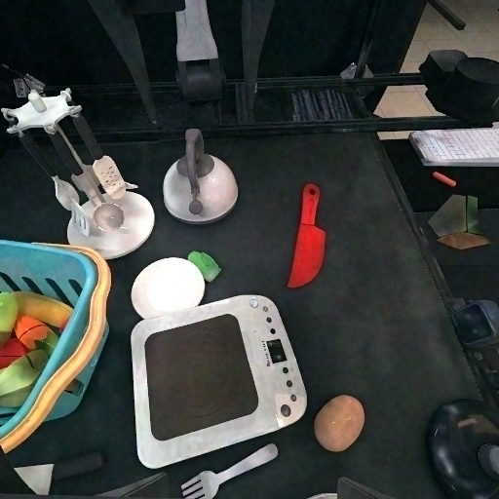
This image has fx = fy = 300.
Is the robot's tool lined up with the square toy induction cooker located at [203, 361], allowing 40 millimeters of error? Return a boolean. False
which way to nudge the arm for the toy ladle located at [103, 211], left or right Pretty sure it's left.
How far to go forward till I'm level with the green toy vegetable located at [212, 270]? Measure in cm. 31.2 centimeters in the pointing direction.
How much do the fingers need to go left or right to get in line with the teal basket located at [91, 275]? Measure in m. 0.159 meters to the left, roughly.
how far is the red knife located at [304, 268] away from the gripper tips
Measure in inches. About 12.8 inches.
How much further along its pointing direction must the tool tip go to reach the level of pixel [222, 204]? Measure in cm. Approx. 37.2 centimeters.
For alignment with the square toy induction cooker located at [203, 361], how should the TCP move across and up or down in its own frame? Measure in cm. It's 5.8 centimeters to the left and 6.9 centimeters down.
